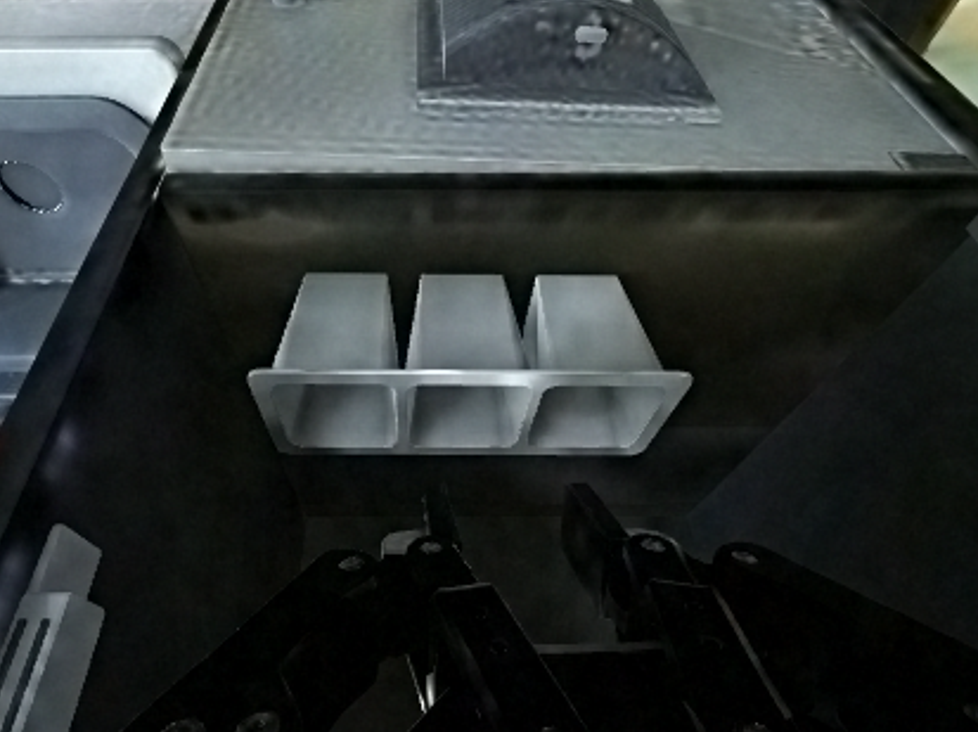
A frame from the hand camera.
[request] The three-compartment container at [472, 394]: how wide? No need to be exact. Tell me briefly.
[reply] About 7 cm.
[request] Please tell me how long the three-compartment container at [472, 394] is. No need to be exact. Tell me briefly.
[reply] 12 cm or so.
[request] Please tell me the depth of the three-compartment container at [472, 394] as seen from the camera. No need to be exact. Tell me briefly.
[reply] The depth is 21 cm.
